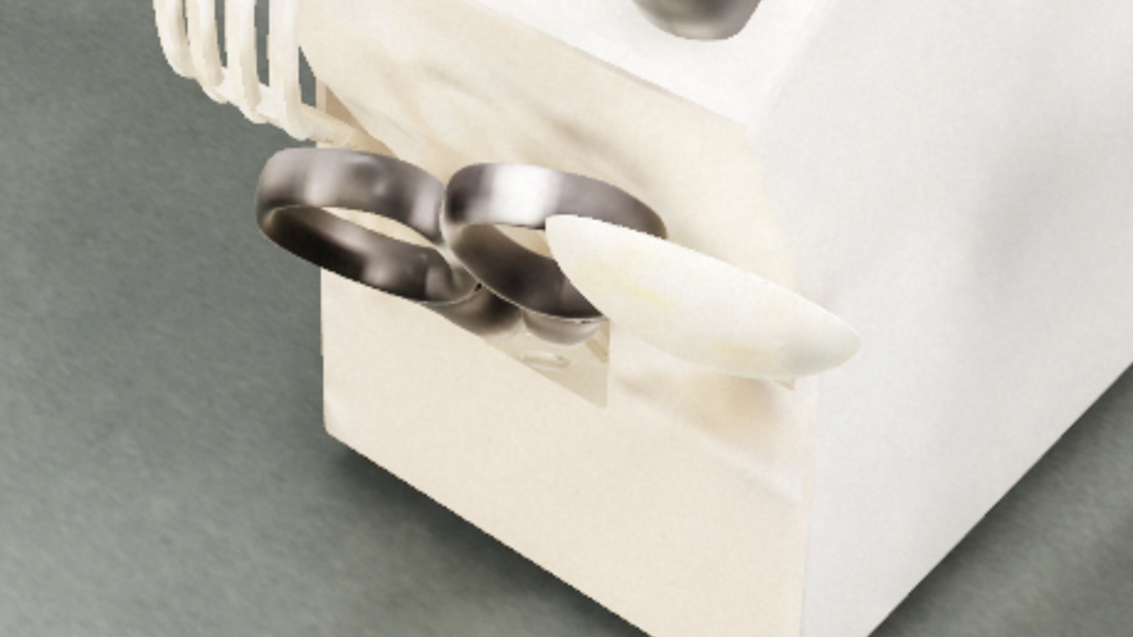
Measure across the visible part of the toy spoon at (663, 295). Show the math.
Actual size ≈ 2.8 cm
Opposite edges: (550, 250), (839, 365)
Apparent size = sqrt((839 - 550)^2 + (365 - 250)^2) = 311 px
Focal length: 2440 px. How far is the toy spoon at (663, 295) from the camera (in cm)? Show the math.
Depth = focal length * actual size / apparent size = 2440 * 2.8 / 311 = 22.0 cm
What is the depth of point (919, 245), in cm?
26.4
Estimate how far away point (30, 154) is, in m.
0.39
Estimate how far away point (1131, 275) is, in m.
0.32
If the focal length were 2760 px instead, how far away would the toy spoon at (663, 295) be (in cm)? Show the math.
Depth = focal length * actual size / apparent size = 2760 * 2.8 / 311 = 24.8 cm
